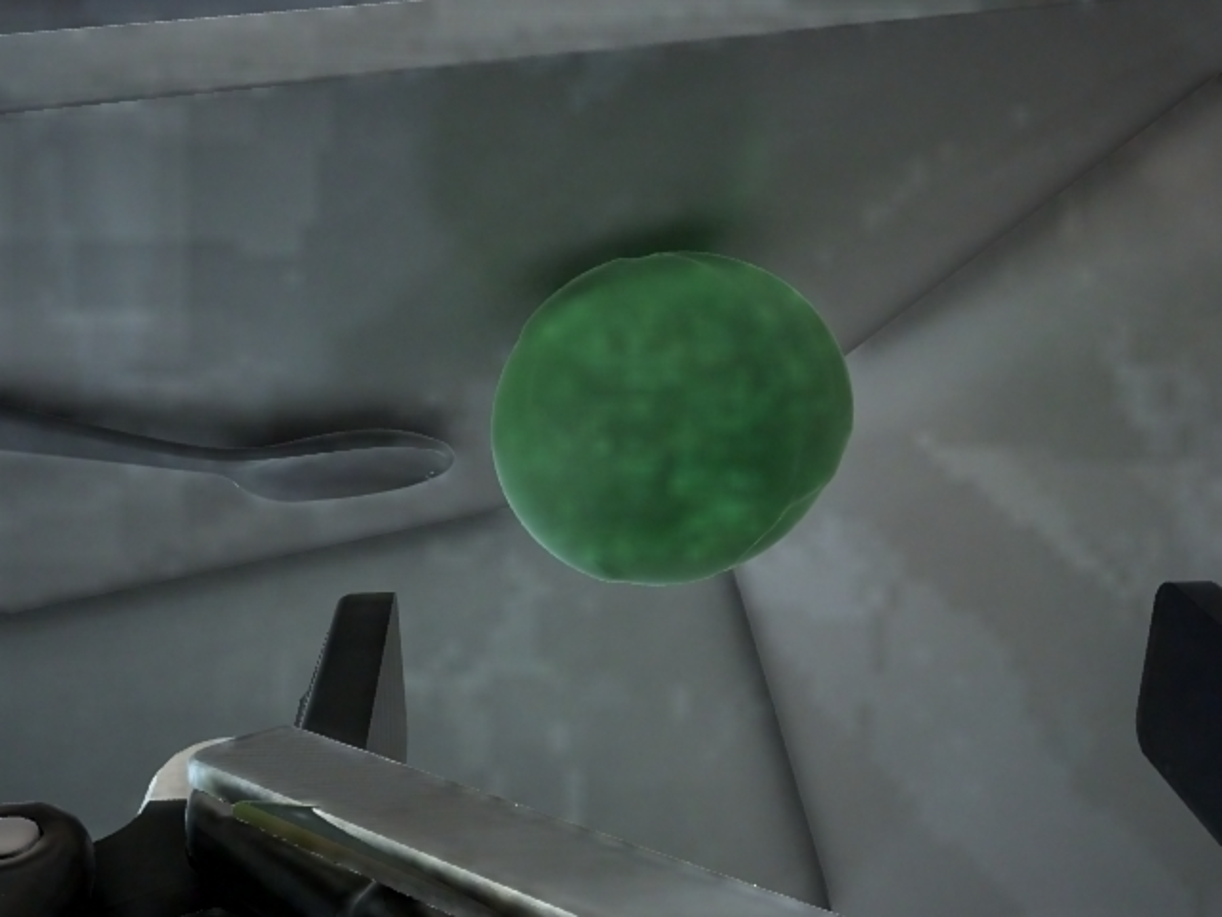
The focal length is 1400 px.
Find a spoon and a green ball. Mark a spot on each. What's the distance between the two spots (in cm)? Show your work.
Spoon: at (35, 434), depth ≈ 23.4 cm
Green ball: at (659, 362), depth ≈ 21.7 cm
Difference in the image plane ≈ 10.5 cm
Depth difference = 23.4 - 21.7 = 1.7 cm
Distance = √(difference in the image plane² + depth difference²) = √(10.5² + 1.7²) = 10.6 cm
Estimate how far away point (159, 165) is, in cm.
16.5
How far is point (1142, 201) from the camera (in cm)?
25.6
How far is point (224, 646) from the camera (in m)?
0.41
